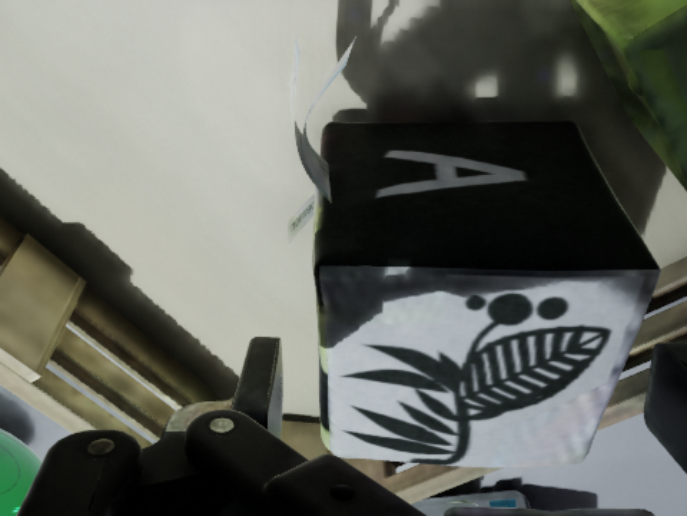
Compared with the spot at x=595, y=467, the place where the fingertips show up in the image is higher.
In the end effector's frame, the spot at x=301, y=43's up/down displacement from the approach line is 0.075 meters up.
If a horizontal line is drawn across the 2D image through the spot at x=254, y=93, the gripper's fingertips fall below it.
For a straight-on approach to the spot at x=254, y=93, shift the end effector 0.056 meters to the left and 0.060 meters up.
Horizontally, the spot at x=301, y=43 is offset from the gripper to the left.
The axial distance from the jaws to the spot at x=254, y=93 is 0.064 meters.
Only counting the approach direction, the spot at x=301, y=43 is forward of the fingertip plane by 0.059 meters.
